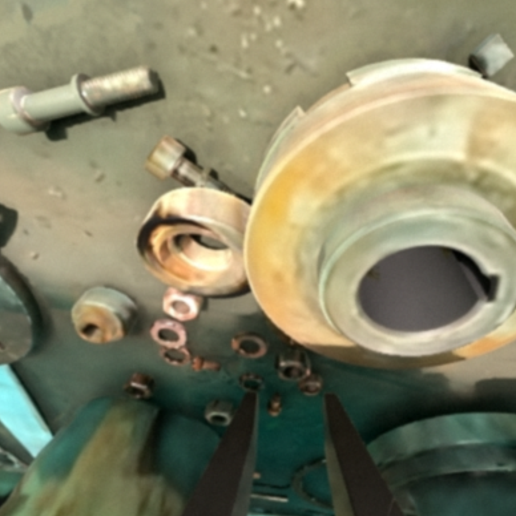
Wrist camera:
does the gripper need to shift right to line up with the small bushing located at column 103, row 325
Return a boolean.
False
How far to go forward till I'm level with the small bushing located at column 103, row 325? Tell me briefly.
0.3 inches ahead.
